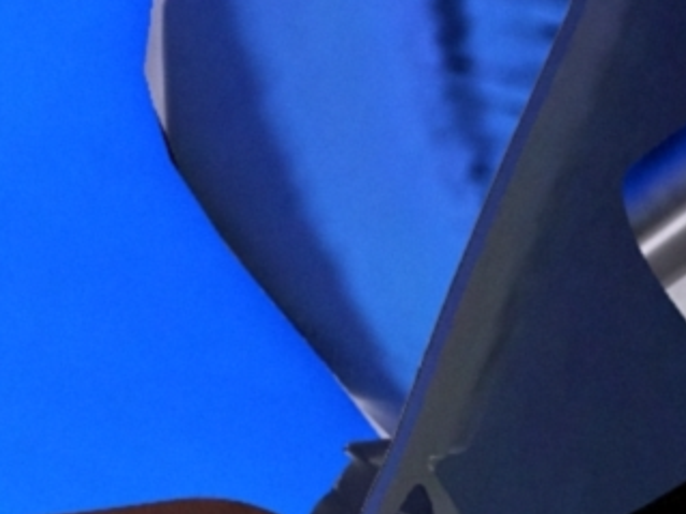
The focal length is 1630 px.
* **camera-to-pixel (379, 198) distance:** 0.253 m
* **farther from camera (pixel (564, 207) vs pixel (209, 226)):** pixel (209, 226)
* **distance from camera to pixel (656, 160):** 0.096 m
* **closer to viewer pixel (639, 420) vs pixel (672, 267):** pixel (672, 267)
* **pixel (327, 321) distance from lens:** 0.276 m
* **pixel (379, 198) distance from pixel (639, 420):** 0.121 m
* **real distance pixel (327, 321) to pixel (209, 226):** 0.032 m
